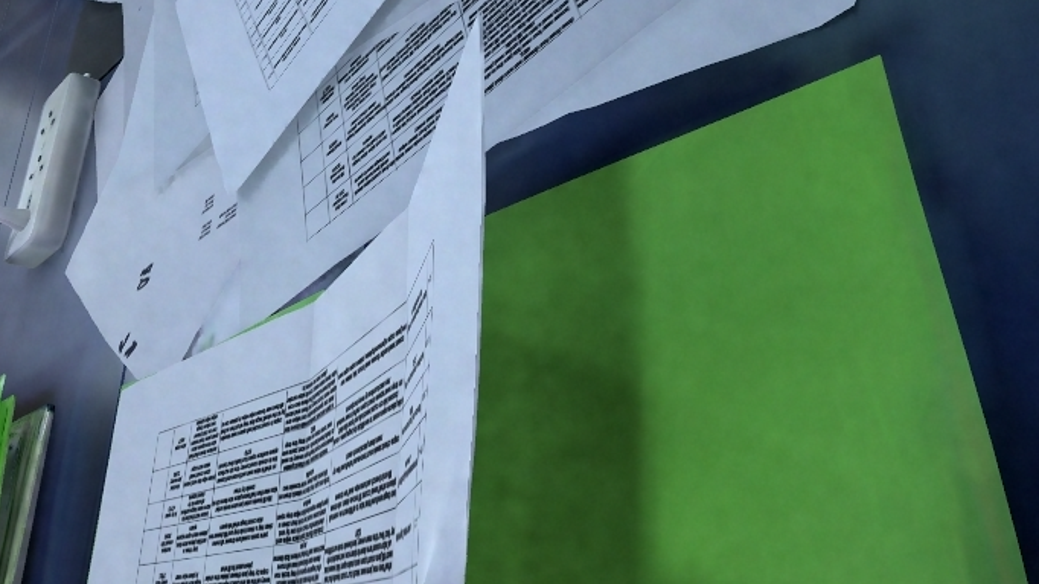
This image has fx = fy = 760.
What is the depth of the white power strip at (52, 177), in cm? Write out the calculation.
Physical size: about 15.1 cm
Endpoints: (30, 268), (79, 74)
Size in pixels = sqrt((79 - 30)^2 + (268 - 74)^2) = 200 px
Distance = focal length * physical size / size in pixels = 760 * 15.1 / 200 = 57.4 cm
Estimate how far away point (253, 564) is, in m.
0.285
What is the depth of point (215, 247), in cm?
38.3
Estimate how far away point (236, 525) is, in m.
0.299
